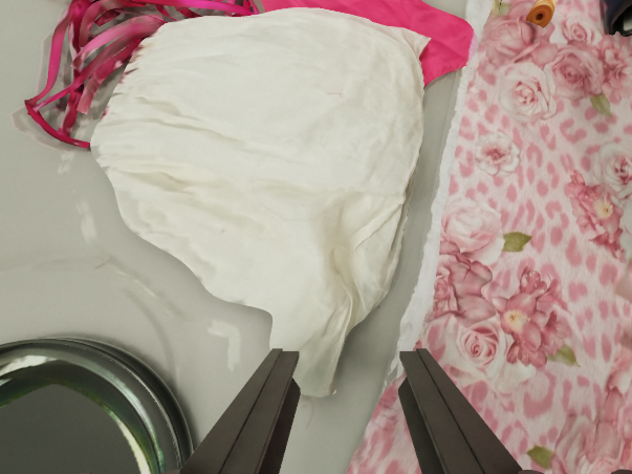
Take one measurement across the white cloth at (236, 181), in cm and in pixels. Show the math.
Physical span ~ 21.5 cm
Opposite edges: (90, 145), (405, 224)
Span in the image = sqrt((405 - 90)**2 + (224 - 145)**2) = 325 px
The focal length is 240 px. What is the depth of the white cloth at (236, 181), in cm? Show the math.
Depth = focal length * physical span / span in the image = 240 * 21.5 / 325 = 15.9 cm
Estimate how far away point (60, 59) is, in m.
0.195
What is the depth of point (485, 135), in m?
0.205
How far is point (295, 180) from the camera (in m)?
0.151
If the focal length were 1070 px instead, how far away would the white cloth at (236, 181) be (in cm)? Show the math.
Depth = focal length * physical span / span in the image = 1070 * 21.5 / 325 = 70.8 cm
